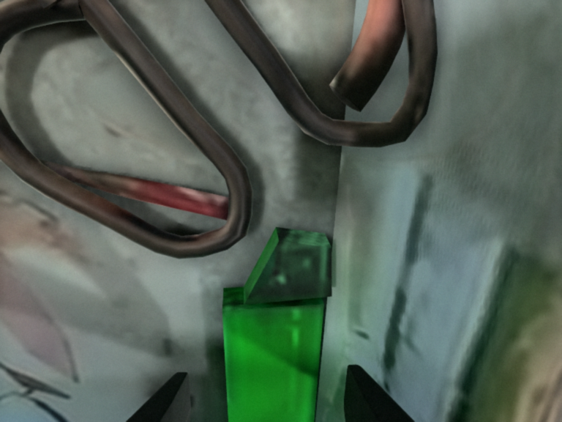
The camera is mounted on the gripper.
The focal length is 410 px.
[request] From the camera, how far is pixel (257, 61)?
[reply] Approximately 2.9 inches.
[request] Give the depth of the shears near (26, 12) relative to the camera.
[reply] Approximately 2.8 inches.
[request] Estimate the distance from the camera to the green lighter near (268, 311).
[reply] Approximately 3.9 inches.
